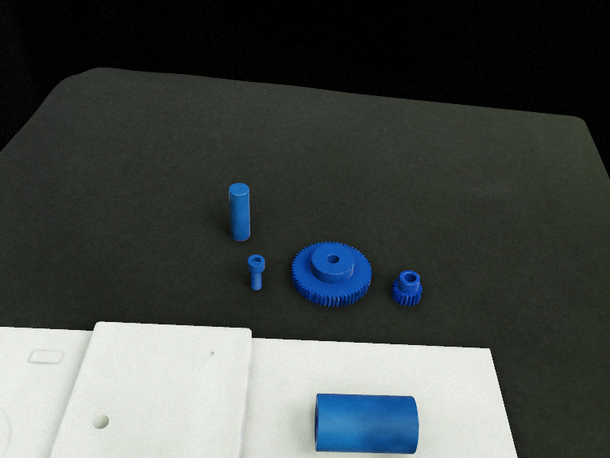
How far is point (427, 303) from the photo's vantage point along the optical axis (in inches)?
18.53

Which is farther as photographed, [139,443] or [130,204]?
[130,204]

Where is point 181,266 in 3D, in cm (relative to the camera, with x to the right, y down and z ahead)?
(-9.8, 3.0, 48.8)

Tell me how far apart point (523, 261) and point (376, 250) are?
12.2 centimetres

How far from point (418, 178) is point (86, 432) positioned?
37.1 centimetres

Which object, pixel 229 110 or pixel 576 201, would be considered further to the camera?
pixel 229 110

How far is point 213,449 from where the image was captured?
35.2 cm

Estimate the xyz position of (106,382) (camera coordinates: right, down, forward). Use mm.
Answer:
(-123, 95, 382)

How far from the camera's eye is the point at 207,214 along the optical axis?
537 mm

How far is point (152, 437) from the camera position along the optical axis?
1.167ft

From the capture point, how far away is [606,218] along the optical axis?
0.558m

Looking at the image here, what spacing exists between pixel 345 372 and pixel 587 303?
0.206 meters

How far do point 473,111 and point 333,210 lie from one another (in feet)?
0.802

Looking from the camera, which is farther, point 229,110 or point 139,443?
point 229,110

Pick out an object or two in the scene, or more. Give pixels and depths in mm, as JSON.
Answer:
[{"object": "thick blue cylinder", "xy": [358, 430], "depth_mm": 349}]

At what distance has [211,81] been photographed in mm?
714

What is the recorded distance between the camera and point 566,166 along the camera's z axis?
61.7 centimetres

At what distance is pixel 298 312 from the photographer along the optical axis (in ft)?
1.501
